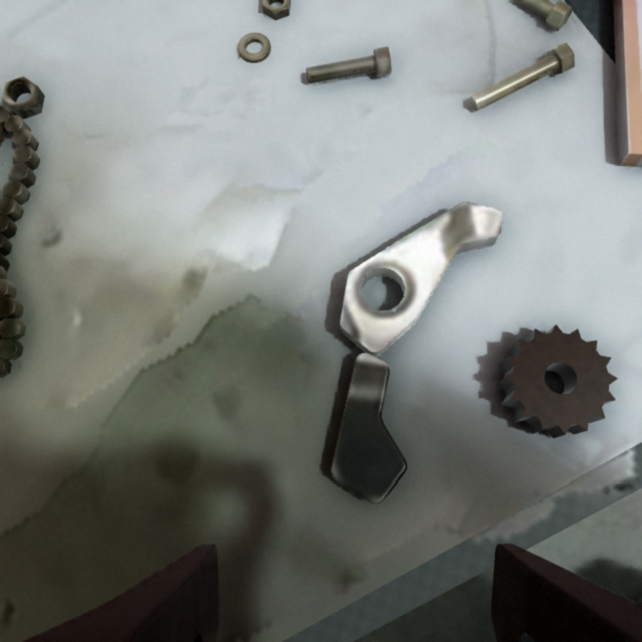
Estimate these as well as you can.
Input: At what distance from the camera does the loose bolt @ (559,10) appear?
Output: It's about 22.0 cm away.
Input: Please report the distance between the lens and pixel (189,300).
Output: I'd estimate 20.8 cm.
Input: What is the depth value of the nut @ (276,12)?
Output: That's 23.1 cm.
